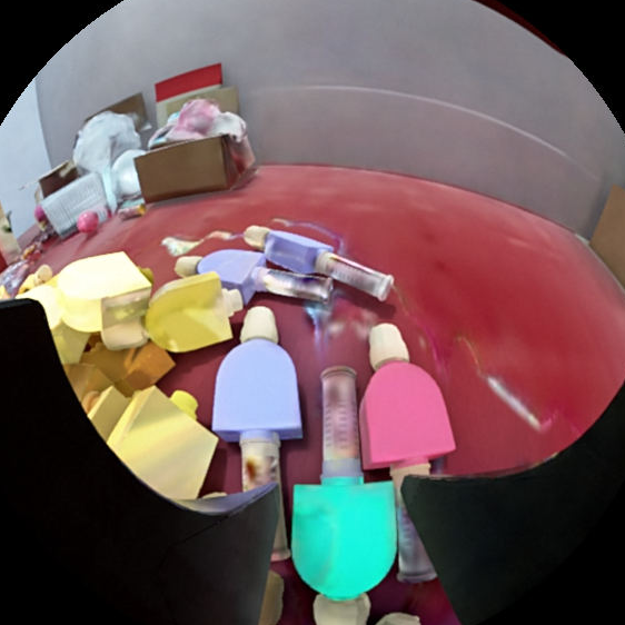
Depth comparison between the purple toy near (240, 269) and the yellow toy near (175, 326): which is farther? Out of the purple toy near (240, 269) and the yellow toy near (175, 326), the one further from the camera is the purple toy.
For this photo, is the spot at pixel (176, 269) or the teal toy near (337, 544) closer to the camera? Measured from the camera, the closer of the spot at pixel (176, 269) and the teal toy near (337, 544) is the teal toy near (337, 544).
camera to the white plastic bag near (97, 134) distance pls Looking through the camera, the white plastic bag near (97, 134) is about 357 millimetres away.
Judging from the image, how far is the spot at pixel (330, 170) from the spot at pixel (99, 304)? The Euclidean distance from the spot at pixel (330, 170) to the spot at pixel (99, 304) measures 623 millimetres.
Who is nearer to the camera, the spot at pixel (482, 417) or the spot at pixel (330, 170)? Looking at the spot at pixel (482, 417) and the spot at pixel (330, 170), what sits nearer the lens is the spot at pixel (482, 417).
How far away from the viewer does the spot at pixel (444, 291) sit? Relative to the camera, the spot at pixel (444, 291) sits at a depth of 238 millimetres.
Estimate how far the yellow toy near (175, 326) lies from the purple toy near (240, 269) in the physical scene. The purple toy near (240, 269) and the yellow toy near (175, 326) are 85 millimetres apart.
Where along the depth axis is the spot at pixel (407, 558), counting from the camera? In this image, the depth of the spot at pixel (407, 558) is roughly 73 millimetres.
